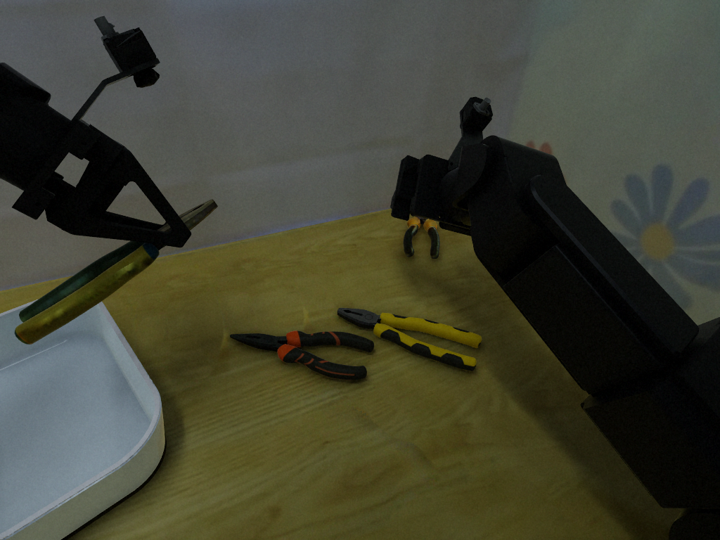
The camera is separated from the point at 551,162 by 348 mm.
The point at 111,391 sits 427 mm from the camera.
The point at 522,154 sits 339 mm from the camera.
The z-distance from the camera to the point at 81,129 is 248 mm.
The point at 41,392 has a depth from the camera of 424 mm.
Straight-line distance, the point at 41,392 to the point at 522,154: 513 mm.
